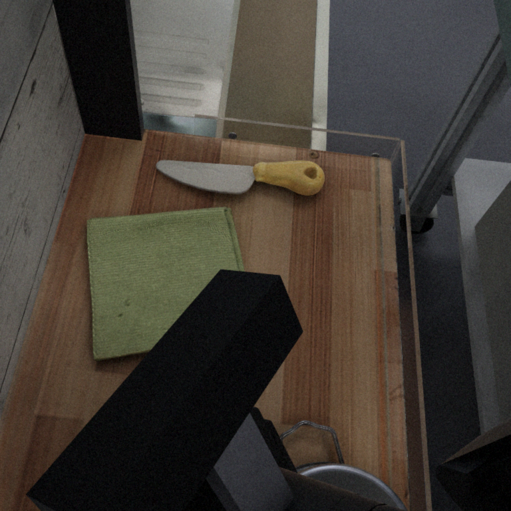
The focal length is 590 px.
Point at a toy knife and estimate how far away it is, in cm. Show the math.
Pixel: (303, 179)
Opposite edges: (169, 177), (324, 177)
Size in the image = 324 - 169 = 155 px
True size ≈ 11.7 cm
Distance from the camera = focal length × true size / size in the image = 590 × 11.7 / 155 = 44.5 cm
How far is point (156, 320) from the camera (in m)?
0.386
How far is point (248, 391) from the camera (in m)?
0.178
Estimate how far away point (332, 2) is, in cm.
136.6
